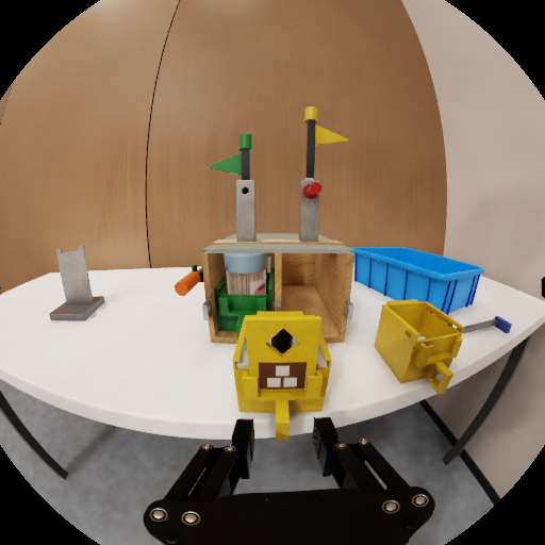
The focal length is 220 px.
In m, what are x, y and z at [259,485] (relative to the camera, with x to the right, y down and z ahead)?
(-0.040, 0.649, 0.453)

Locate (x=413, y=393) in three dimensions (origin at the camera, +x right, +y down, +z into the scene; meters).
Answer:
(0.122, 0.105, 0.146)

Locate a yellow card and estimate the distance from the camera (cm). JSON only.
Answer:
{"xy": [263, 361], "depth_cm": 12.0}

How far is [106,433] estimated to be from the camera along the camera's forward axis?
52.9 cm

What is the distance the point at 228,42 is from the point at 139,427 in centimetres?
89.2

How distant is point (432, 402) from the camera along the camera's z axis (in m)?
0.640

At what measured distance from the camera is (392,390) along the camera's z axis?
14.9 cm

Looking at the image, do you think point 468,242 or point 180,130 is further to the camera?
point 468,242

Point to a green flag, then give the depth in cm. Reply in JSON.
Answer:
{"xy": [240, 162], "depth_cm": 22.6}

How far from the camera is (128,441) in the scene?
1.746ft

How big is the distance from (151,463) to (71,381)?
676 mm

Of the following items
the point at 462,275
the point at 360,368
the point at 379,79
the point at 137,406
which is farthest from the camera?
the point at 379,79

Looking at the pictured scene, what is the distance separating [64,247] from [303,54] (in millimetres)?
1004

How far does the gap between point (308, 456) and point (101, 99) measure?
1373 mm

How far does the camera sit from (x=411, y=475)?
40.2cm

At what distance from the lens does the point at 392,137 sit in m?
0.547

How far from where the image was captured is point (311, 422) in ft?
0.445

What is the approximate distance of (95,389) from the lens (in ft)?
0.434

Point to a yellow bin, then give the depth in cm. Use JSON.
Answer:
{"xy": [428, 319], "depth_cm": 19.2}

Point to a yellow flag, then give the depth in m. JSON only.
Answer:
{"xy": [314, 135], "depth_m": 0.215}

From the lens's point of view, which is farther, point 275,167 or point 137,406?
point 275,167

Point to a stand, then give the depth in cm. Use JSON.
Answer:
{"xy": [76, 268], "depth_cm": 26.5}
